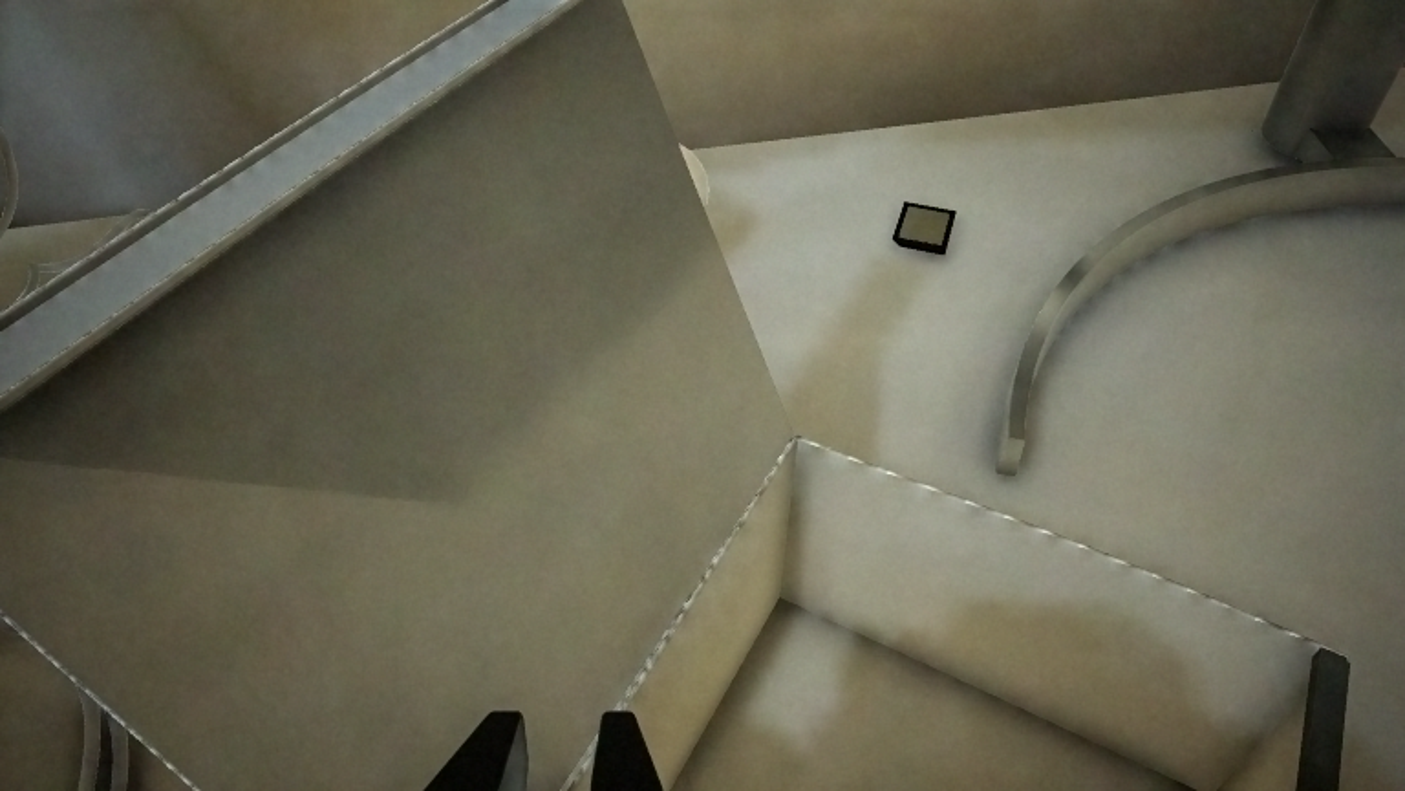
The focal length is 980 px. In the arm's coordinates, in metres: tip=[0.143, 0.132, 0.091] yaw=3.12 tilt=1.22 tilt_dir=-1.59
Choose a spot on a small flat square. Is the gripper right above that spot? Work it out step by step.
Small flat square: pixel (926, 218)
Where the gripper would land: below the image
Gap right in the image: about 0.116 m
Gap up in the image: about 0.309 m
Image right, in the arm's axes = (cos(yaw), sin(yaw)) = (cos(3.12), sin(3.12)) = (-1.000, 0.022)
Image up, in the arm's axes = (-sin(yaw), cos(yaw)) = (-0.022, -1.000)
Move = gap right * image right + gap up * image up = 0.116 * (-1.000, 0.022) + 0.309 * (-0.022, -1.000) = (-0.123, -0.306) m
Target = tip + move = (0.143, 0.132) + (-0.123, -0.306) = (0.020, -0.174) m
Length of the move = sqrt((-0.123)^2 + (-0.306)^2) = 0.330 m
Lined up (within 0.02 m)? 0.330 >= 0.02, so no
